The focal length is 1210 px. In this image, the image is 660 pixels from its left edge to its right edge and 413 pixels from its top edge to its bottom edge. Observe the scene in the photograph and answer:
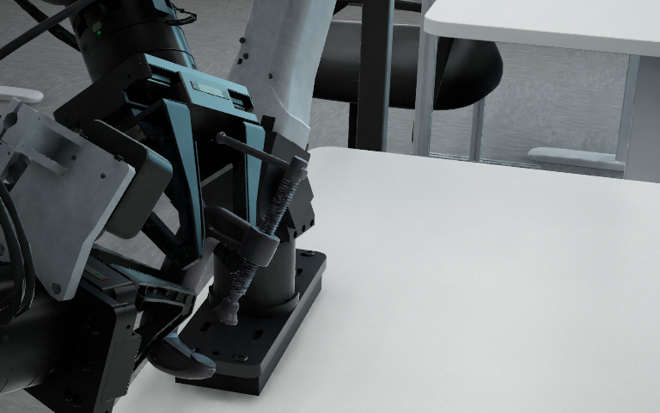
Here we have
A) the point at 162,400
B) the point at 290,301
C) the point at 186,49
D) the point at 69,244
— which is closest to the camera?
the point at 69,244

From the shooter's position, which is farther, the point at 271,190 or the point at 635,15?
the point at 635,15

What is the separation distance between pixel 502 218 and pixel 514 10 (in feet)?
2.989

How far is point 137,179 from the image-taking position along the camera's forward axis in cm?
53.6

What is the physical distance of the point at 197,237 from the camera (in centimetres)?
60.6

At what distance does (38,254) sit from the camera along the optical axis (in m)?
0.545

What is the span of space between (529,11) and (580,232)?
3.060 feet

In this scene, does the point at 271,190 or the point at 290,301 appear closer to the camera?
the point at 271,190

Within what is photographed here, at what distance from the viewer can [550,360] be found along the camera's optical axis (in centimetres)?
92.1

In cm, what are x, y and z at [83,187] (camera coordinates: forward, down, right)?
(53.7, -0.9, -11.0)

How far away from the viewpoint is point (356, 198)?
1213 mm

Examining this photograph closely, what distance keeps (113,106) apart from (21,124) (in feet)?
0.275

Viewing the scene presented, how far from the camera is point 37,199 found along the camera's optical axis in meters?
0.546

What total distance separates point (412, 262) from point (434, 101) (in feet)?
4.496

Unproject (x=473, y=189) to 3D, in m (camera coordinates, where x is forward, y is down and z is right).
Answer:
(1.246, -0.017, 0.149)

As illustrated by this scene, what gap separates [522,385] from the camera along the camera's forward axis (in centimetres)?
88.5

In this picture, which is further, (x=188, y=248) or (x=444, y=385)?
(x=444, y=385)

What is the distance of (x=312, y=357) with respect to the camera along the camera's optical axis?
0.912m

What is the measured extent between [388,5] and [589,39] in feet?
1.916

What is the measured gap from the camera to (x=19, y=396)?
7.202ft

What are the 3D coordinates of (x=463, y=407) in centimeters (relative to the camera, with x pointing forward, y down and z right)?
(85.4, 14.2, 9.5)

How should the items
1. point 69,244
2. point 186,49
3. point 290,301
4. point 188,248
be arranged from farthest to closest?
point 290,301 → point 186,49 → point 188,248 → point 69,244

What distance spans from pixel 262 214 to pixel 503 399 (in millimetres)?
218
